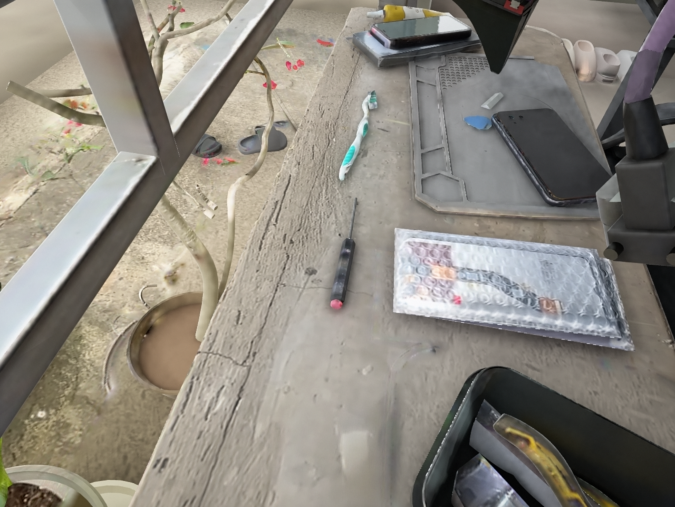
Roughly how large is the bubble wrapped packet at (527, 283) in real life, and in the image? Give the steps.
Real size ≈ 17.4 cm
Endpoints: (394, 269), (609, 293)
Apparent size = sqrt((609 - 394)^2 + (293 - 269)^2) = 216 px
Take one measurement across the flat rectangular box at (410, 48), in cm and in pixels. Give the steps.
Real size ≈ 18.2 cm
Endpoints: (358, 48), (475, 49)
Apparent size = sqrt((475 - 358)^2 + (49 - 48)^2) = 117 px
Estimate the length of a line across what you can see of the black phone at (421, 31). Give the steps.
Real size ≈ 15.1 cm
Endpoints: (373, 37), (468, 26)
Apparent size = sqrt((468 - 373)^2 + (37 - 26)^2) = 96 px
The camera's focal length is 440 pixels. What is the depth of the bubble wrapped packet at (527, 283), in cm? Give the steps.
Depth = focal length * real size / apparent size = 440 * 17.4 / 216 = 35.4 cm
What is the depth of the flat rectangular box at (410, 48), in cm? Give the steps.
Depth = focal length * real size / apparent size = 440 * 18.2 / 117 = 68.4 cm
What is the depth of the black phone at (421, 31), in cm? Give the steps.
Depth = focal length * real size / apparent size = 440 * 15.1 / 96 = 69.2 cm
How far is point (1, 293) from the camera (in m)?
0.196
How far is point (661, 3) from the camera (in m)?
0.746
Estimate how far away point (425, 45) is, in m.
0.658
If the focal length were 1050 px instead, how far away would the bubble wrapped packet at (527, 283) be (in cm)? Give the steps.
Depth = focal length * real size / apparent size = 1050 * 17.4 / 216 = 84.6 cm
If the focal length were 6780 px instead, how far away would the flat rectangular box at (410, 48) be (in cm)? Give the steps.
Depth = focal length * real size / apparent size = 6780 * 18.2 / 117 = 1054.7 cm
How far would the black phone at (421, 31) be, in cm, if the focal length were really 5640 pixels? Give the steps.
Depth = focal length * real size / apparent size = 5640 * 15.1 / 96 = 887.1 cm
